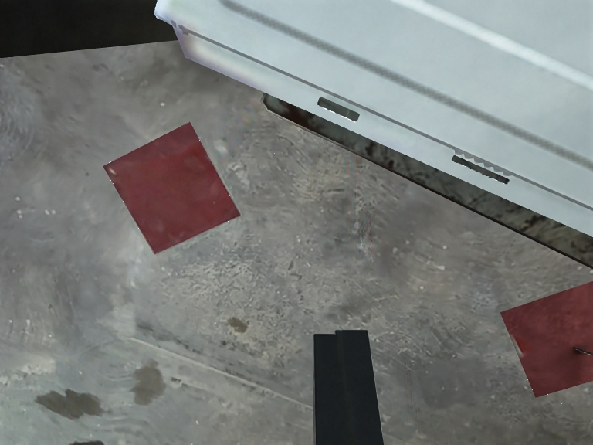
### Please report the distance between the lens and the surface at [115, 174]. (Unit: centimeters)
Approx. 139.2 cm

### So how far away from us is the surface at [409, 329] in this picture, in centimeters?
Approx. 141.8 cm

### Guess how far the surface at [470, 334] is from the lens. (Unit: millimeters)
Approx. 1401 mm

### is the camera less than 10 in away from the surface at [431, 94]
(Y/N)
Y

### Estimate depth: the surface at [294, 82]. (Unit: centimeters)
Approx. 17.3 cm

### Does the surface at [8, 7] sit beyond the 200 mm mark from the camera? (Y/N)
Y

